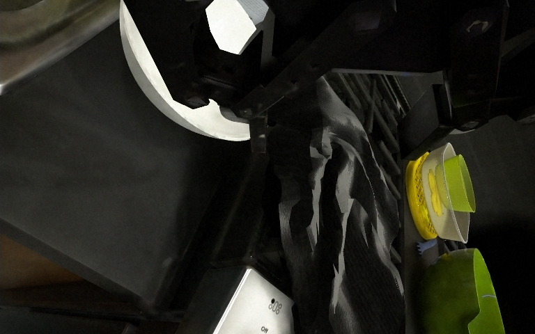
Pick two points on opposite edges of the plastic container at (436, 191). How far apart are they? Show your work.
Actual span ≈ 17.7 cm
Edge pixels: (434, 150), (454, 240)
Span in pixels = √((454 - 434)² + (240 - 150)²) = 92 px
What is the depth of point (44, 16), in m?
0.25
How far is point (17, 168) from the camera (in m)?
0.21
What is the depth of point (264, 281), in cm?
24.7
